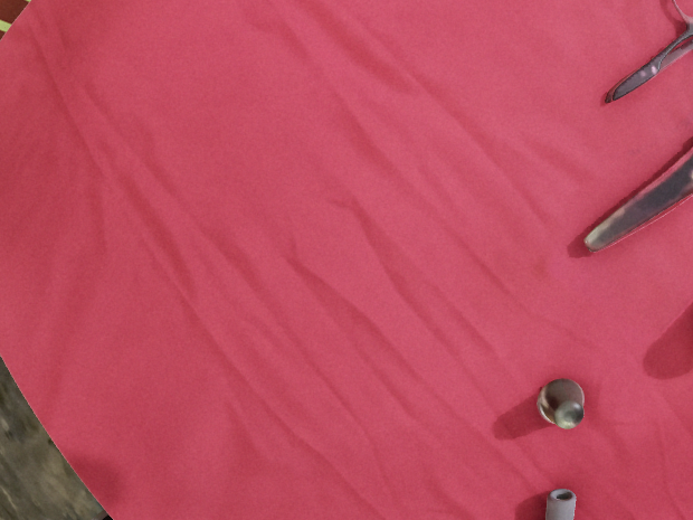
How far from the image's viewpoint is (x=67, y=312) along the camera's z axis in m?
0.221

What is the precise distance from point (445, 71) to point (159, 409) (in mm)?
199

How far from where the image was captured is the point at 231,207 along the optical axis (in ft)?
0.638

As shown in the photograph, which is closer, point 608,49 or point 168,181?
point 608,49

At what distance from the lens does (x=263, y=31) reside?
188mm

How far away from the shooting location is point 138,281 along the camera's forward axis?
0.208m

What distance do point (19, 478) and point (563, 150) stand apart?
6.099 feet

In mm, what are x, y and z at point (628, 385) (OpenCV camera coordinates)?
(113, 50, 159)

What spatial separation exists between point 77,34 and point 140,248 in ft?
0.450

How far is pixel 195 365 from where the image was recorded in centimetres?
20.3

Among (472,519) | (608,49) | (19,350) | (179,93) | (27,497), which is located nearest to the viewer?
(608,49)

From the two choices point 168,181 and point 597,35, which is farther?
point 168,181

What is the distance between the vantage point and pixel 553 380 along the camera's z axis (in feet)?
0.541

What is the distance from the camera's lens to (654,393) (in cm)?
15.7

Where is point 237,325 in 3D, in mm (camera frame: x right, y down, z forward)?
(-47, 27, 196)

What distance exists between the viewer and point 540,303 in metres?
0.167

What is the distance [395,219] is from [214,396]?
113 millimetres
